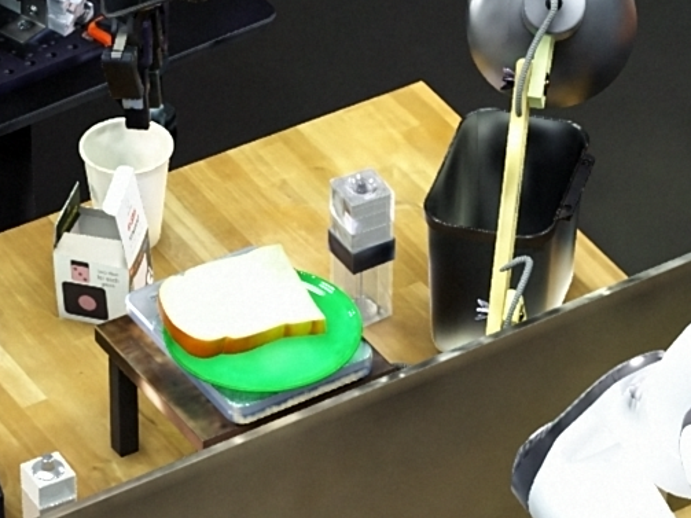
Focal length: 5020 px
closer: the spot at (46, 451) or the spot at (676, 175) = spot at (46, 451)
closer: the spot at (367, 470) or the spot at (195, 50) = spot at (367, 470)
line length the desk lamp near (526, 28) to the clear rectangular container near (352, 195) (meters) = 0.34
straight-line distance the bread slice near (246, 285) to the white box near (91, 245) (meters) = 0.27
